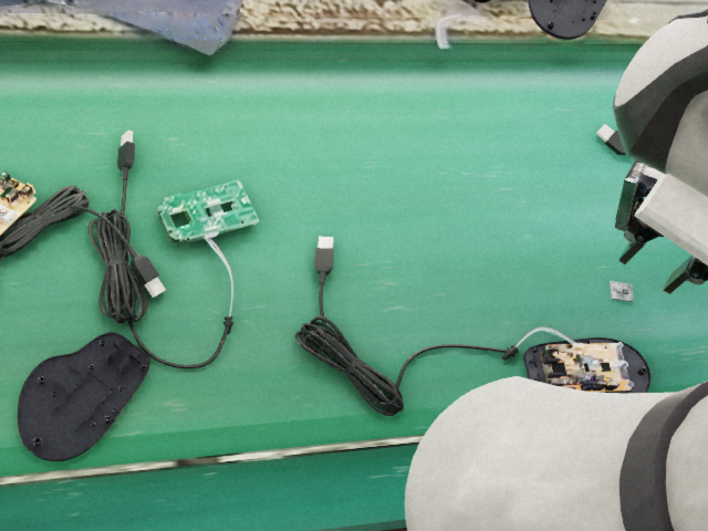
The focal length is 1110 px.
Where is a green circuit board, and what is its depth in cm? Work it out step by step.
Location: (220, 219)
Edge pixels: (164, 223), (249, 200)
Apparent size = √((249 - 164)² + (223 - 200)²) = 88 px
True size ≈ 7.6 cm
Distance = focal length · true size / apparent size = 1110 · 7.6 / 88 = 95.9 cm
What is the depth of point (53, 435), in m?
0.812
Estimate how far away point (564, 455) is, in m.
0.448
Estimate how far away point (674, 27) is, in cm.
65.0
